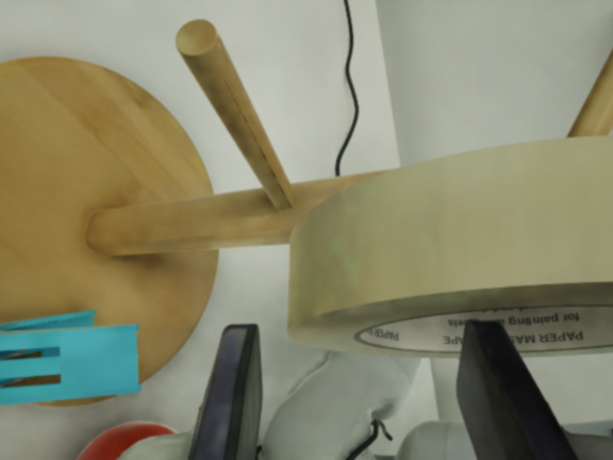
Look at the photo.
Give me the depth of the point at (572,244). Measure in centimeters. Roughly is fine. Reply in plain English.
The depth is 7cm.
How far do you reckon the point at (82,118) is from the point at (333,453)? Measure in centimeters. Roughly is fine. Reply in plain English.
Roughly 24cm.
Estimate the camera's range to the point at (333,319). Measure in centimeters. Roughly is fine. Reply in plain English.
Somewhere near 10cm.
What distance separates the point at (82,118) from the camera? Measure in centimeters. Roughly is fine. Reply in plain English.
Roughly 23cm from the viewpoint.
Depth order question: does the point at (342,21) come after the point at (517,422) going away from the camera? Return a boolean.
true
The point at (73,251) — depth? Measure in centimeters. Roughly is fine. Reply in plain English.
I'd say 22cm.
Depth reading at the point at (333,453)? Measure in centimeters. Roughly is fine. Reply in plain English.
About 31cm from the camera.
